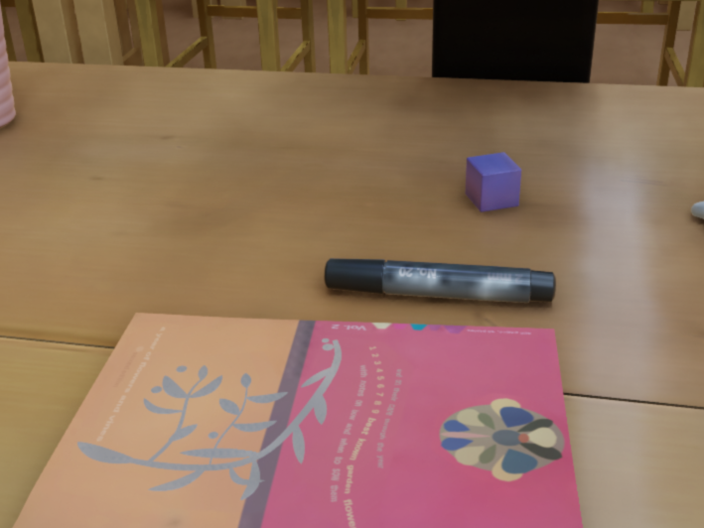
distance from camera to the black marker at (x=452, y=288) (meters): 0.519
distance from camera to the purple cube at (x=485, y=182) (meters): 0.607
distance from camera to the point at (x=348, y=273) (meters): 0.528
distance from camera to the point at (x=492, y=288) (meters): 0.516
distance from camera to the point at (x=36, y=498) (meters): 0.381
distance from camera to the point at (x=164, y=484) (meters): 0.385
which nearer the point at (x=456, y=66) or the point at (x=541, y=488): point at (x=541, y=488)
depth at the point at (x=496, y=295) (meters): 0.517
